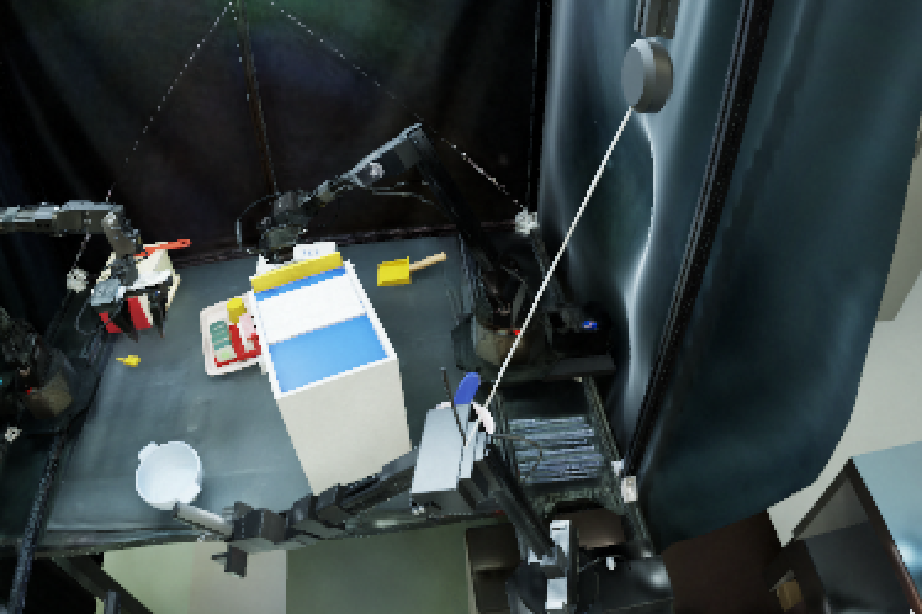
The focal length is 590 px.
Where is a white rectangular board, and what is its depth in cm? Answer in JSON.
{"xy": [279, 326], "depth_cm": 80.3}
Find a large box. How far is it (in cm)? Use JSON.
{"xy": [361, 393], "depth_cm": 77.4}
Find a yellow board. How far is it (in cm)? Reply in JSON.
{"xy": [301, 270], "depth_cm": 87.5}
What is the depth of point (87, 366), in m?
1.017
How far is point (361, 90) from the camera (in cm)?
108.5
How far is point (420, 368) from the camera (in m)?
1.089
